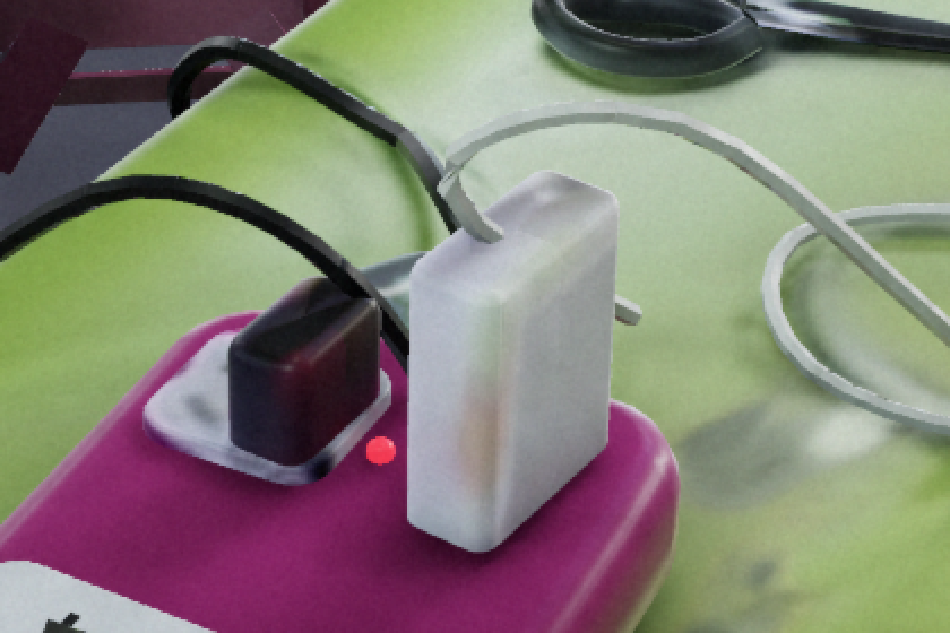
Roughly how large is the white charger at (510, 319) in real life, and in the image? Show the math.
Real size: about 6.0 cm
Edges: (499, 544), (518, 183)
Size in pixels = sqrt((518 - 499)^2 + (544 - 183)^2) = 361 px
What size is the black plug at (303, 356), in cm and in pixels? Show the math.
Real size: about 3.3 cm
Edges: (303, 278), (303, 463)
Size in pixels = 463 - 278 = 185 px
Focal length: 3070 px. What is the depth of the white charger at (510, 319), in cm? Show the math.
Depth = focal length * real size / size in pixels = 3070 * 6.0 / 361 = 51.0 cm
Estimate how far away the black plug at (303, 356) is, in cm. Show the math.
Depth = focal length * real size / size in pixels = 3070 * 3.3 / 185 = 54.8 cm
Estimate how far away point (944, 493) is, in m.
0.59
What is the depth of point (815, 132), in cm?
70.3
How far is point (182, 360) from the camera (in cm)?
55.6
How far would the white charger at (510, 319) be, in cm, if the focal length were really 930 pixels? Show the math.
Depth = focal length * real size / size in pixels = 930 * 6.0 / 361 = 15.5 cm
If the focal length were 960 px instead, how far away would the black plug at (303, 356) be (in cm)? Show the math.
Depth = focal length * real size / size in pixels = 960 * 3.3 / 185 = 17.1 cm
